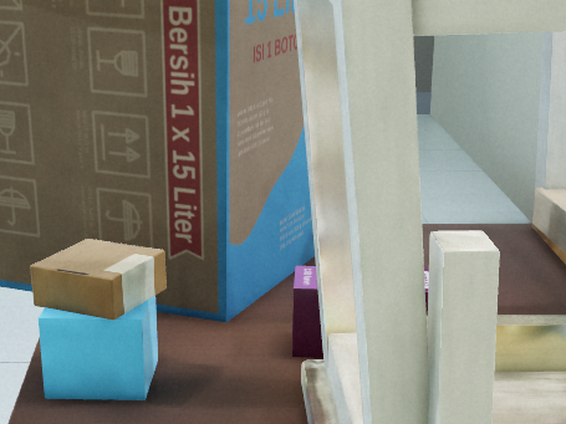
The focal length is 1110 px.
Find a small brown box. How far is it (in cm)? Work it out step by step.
Location: (75, 289)
Endpoints: (29, 268), (165, 288)
Apparent size = sqrt((165 - 29)**2 + (288 - 268)**2) = 137 px
Actual size ~ 11.7 cm
Distance from the camera = focal length * actual size / apparent size = 1110 * 11.7 / 137 = 94.8 cm
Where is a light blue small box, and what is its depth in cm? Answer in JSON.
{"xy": [122, 343], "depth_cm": 92.3}
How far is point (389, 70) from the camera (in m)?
0.562
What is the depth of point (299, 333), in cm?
102.5
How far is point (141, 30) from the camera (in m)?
1.028
